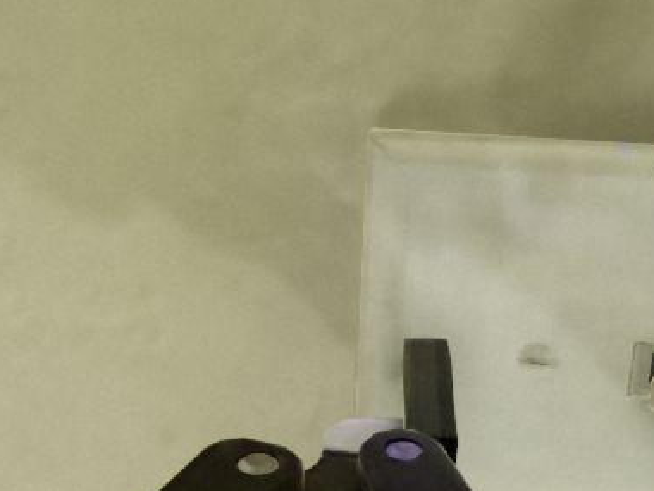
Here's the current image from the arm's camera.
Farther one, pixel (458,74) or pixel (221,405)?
pixel (221,405)

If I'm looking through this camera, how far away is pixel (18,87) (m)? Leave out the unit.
0.180

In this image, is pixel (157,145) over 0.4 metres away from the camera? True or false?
false

